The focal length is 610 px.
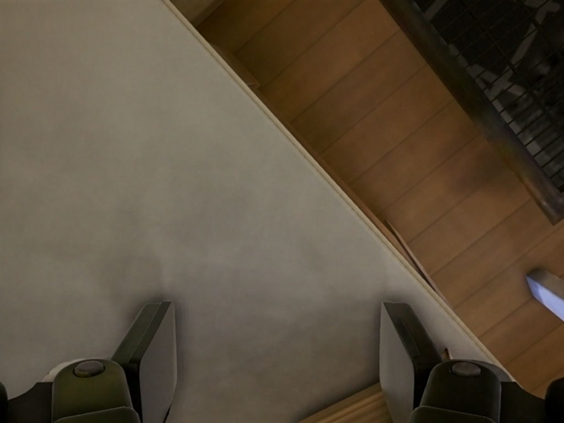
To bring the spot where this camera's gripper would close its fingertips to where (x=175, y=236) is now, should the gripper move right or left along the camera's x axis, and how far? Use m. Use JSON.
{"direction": "left", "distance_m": 0.026}

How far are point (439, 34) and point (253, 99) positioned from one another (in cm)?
65.9

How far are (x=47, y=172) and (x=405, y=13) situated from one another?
668mm

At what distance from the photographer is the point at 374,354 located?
160mm

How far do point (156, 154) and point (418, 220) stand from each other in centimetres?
68.2

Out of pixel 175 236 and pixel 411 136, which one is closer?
pixel 175 236

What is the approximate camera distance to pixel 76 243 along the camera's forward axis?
0.510ft

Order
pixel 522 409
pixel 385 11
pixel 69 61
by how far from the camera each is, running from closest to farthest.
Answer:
pixel 522 409 → pixel 69 61 → pixel 385 11

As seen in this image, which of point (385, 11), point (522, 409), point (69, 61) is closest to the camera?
point (522, 409)

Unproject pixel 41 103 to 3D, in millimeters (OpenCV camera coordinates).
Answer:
(-59, -26, 148)

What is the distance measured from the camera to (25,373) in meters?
0.163

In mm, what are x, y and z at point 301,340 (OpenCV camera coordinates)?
(5, 34, 160)

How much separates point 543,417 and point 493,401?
0.043 feet

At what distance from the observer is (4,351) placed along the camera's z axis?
162 millimetres

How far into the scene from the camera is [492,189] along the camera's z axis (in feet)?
2.586

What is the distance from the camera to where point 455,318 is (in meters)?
0.164

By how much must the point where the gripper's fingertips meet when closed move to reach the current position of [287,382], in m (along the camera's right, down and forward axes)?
(0.002, 0.014, 0.009)

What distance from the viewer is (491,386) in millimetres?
100

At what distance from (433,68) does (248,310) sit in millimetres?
664

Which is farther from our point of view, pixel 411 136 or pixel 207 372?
pixel 411 136

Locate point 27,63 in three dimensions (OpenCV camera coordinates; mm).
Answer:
(-61, -36, 146)

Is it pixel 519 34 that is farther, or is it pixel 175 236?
pixel 519 34

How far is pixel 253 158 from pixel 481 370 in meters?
0.073

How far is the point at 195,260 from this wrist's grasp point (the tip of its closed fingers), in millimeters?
29

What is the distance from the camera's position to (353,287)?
15.6cm

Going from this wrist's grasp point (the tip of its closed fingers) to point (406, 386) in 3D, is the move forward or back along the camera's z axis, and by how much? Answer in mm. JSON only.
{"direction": "back", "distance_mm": 34}

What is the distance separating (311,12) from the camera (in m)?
0.749
